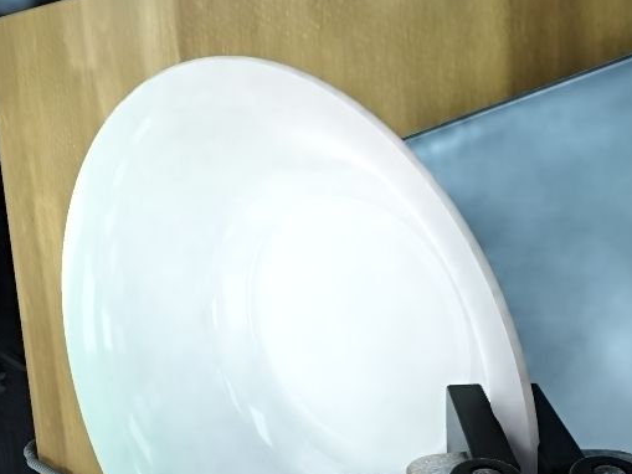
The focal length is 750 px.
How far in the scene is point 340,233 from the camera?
215mm

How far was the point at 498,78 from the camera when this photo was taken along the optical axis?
0.795 feet

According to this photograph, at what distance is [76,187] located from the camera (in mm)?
220

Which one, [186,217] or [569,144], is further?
[186,217]

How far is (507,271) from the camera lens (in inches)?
8.75

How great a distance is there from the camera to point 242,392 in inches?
9.78

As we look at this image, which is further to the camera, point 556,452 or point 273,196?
point 273,196

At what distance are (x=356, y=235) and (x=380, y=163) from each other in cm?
6.2

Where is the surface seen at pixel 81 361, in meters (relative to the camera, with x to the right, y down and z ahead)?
(-0.074, 0.039, 0.240)

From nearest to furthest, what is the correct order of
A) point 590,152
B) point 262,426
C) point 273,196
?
point 590,152 → point 273,196 → point 262,426

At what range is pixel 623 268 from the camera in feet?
0.66

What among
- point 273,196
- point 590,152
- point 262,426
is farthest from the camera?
point 262,426

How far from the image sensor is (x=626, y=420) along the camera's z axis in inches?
8.13

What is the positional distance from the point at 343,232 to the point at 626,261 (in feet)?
0.25

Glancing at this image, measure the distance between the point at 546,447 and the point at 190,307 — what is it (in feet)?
0.46

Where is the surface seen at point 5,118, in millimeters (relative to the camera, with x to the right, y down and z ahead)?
(-185, -71, 452)

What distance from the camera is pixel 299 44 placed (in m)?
0.29

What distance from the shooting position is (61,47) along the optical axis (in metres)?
0.40

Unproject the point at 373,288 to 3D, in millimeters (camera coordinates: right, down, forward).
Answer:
(16, 14, 211)

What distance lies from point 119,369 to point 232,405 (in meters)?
0.04

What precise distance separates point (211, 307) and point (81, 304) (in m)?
0.04

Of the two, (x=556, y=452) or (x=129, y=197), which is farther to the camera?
(x=129, y=197)

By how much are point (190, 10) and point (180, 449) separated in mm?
191
